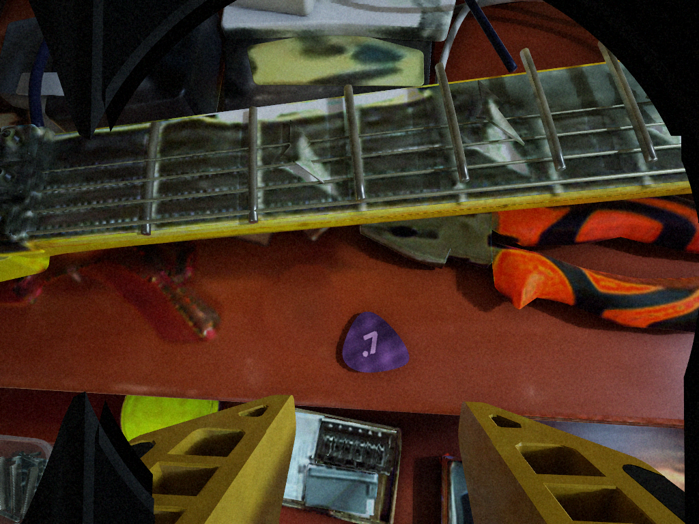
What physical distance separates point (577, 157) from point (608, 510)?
92 millimetres

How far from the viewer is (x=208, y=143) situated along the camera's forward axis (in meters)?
0.121

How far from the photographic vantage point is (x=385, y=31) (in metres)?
0.192

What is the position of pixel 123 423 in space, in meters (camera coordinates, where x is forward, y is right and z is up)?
(0.365, -0.219, -0.157)

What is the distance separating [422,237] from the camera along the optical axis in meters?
0.157

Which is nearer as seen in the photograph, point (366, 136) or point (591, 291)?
point (366, 136)

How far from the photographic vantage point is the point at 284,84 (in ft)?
0.621

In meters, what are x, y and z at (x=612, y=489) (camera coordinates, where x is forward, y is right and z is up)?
(0.060, 0.042, -0.036)

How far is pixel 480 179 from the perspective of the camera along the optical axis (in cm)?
11.2

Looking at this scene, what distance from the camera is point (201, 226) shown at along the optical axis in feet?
0.368

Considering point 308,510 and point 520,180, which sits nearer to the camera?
point 520,180

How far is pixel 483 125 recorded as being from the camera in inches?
4.65

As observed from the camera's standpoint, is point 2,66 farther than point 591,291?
Yes

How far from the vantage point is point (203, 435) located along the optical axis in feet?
0.259

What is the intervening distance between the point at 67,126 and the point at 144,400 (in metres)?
0.294

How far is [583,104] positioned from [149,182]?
138 millimetres

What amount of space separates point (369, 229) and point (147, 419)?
1.102 ft

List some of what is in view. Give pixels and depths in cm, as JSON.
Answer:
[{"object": "purple guitar pick", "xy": [371, 343], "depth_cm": 15.2}, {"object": "guitar bridge", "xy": [364, 448], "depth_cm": 36.7}, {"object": "tremolo block", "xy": [334, 481], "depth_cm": 35.8}]
